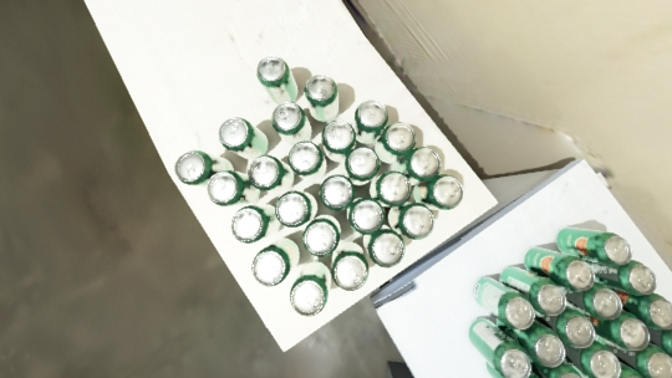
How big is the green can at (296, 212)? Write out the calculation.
Real size ≈ 6.4 cm
Opposite edges: (296, 190), (296, 227)
Size in pixels = 227 - 190 = 37 px
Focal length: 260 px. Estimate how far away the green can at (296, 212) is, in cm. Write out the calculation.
Depth = focal length * real size / size in pixels = 260 * 6.4 / 37 = 45.0 cm
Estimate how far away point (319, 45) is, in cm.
64.6
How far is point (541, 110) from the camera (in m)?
0.794
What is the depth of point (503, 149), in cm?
105.8
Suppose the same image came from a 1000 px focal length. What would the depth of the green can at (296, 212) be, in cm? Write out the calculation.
Depth = focal length * real size / size in pixels = 1000 * 6.4 / 37 = 173.0 cm
